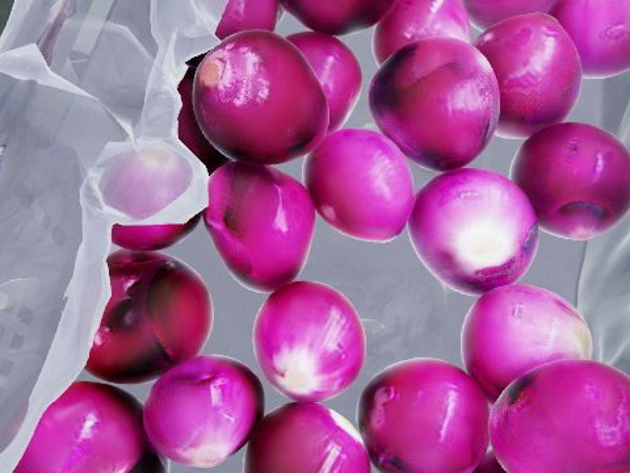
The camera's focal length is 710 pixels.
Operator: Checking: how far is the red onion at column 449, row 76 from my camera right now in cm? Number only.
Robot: 45.6
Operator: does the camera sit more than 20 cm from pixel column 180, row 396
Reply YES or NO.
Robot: YES.
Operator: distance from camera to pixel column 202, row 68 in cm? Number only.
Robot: 43.3
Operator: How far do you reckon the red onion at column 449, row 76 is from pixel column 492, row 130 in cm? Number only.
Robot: 5.5
